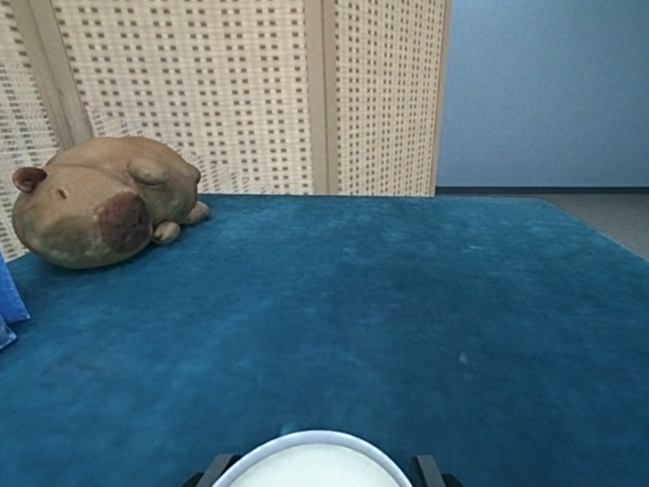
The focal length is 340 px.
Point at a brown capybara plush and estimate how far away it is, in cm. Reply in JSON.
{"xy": [90, 184], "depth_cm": 32.1}
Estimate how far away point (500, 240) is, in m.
0.42
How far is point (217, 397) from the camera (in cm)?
20.3
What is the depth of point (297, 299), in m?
0.30
